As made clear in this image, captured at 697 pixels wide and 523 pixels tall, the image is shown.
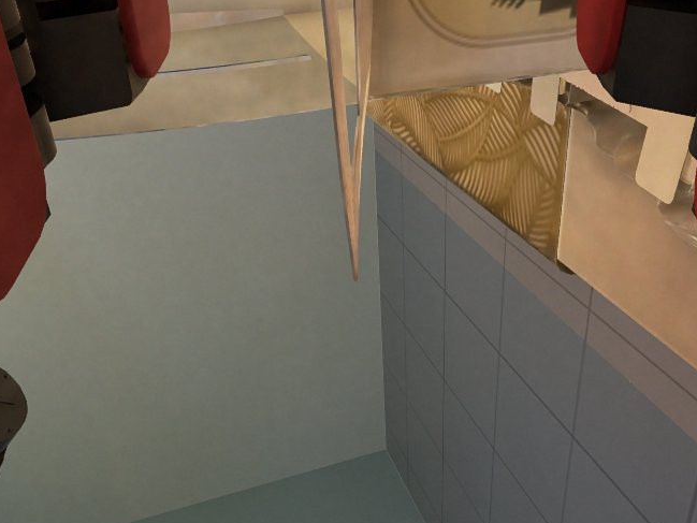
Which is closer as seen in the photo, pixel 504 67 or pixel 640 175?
pixel 504 67

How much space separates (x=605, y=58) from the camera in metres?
0.13

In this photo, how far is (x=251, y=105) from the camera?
204 millimetres

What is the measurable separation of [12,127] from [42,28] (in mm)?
44

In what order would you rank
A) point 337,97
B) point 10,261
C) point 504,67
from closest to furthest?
point 10,261, point 337,97, point 504,67

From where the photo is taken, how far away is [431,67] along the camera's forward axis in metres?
0.21

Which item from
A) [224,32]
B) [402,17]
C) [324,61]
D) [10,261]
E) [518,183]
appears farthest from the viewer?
[518,183]

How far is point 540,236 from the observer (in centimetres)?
38.7

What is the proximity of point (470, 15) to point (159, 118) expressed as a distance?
0.308 ft

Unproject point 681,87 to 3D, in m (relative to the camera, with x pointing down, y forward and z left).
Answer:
(-0.031, 0.122, -0.059)

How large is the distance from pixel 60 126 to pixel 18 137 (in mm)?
111

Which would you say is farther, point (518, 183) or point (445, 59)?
point (518, 183)

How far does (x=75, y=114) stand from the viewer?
129mm

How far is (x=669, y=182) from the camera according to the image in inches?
9.37

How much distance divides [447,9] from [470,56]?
0.058 feet

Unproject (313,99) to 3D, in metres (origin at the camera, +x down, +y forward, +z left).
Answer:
(-0.048, 0.207, 0.010)

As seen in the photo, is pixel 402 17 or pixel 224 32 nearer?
pixel 402 17

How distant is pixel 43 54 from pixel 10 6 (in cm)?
1.7

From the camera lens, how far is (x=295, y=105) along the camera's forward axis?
0.20 meters

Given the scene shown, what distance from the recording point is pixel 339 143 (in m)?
0.10

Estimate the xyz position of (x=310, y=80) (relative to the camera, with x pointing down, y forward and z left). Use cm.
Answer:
(-5.8, 22.4, 1.2)

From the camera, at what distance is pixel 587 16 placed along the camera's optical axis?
0.14m

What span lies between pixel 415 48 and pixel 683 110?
0.10m
